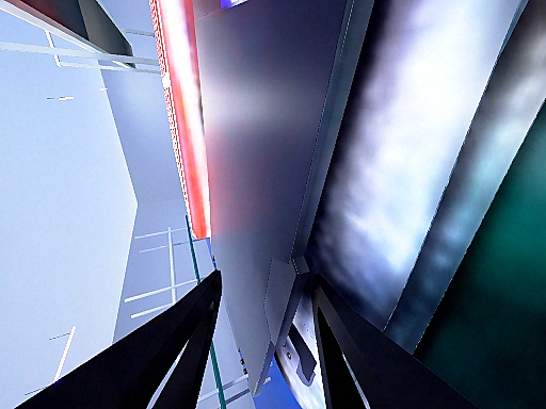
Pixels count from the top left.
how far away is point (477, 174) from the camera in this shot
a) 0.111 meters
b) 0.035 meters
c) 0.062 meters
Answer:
c
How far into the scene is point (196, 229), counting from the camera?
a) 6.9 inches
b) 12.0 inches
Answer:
b
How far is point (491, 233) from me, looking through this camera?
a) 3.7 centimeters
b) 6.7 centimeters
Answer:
b
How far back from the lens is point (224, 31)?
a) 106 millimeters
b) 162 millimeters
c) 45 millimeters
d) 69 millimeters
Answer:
a
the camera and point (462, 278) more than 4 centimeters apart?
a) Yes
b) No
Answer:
a
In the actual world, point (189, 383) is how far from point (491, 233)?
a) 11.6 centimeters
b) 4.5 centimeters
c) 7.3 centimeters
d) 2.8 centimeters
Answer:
a
